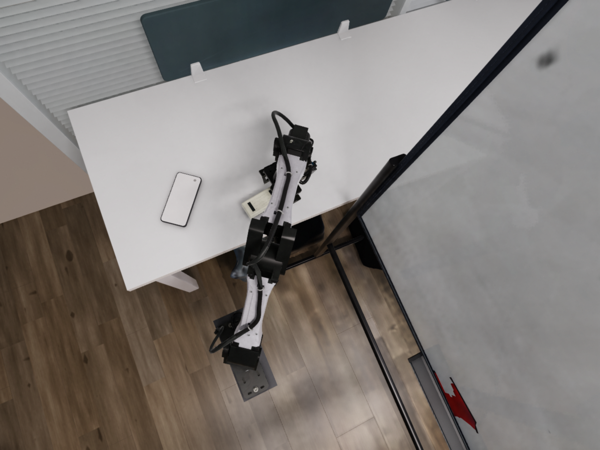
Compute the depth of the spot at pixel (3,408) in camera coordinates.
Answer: 150.9 cm.
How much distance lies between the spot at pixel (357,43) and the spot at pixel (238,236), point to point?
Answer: 82.8 cm.
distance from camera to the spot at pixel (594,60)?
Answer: 34.4 cm.
